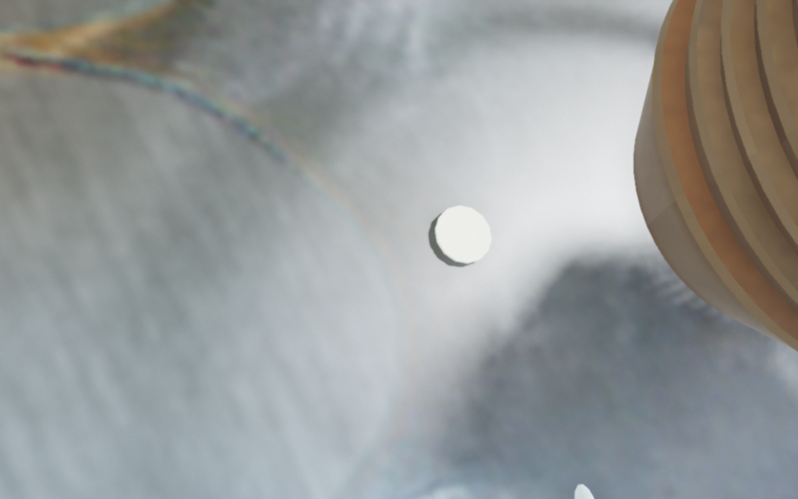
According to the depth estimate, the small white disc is 25.4 cm from the camera.
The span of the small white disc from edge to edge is 1.6 cm.
